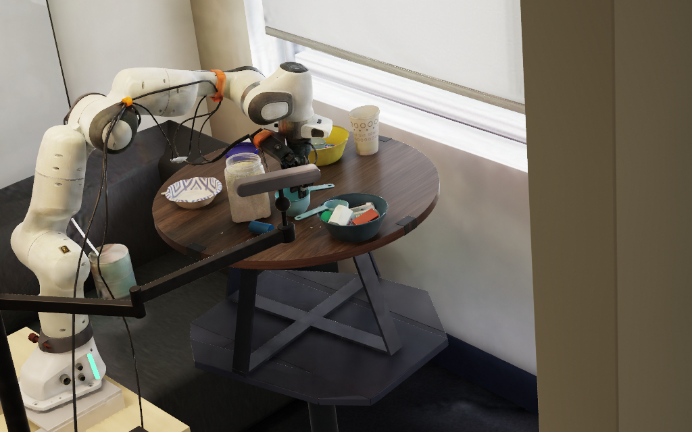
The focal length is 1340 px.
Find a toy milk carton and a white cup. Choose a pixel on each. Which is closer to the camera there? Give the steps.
Toy milk carton: pixel (340, 219), depth ≈ 322.9 cm
White cup: pixel (367, 116), depth ≈ 373.9 cm
Depths: 322.9 < 373.9
Closer: toy milk carton
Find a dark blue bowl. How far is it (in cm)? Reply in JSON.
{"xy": [370, 229], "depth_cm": 324.5}
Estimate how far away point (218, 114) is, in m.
5.16
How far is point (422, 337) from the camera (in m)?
3.63
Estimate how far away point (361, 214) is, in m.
3.25
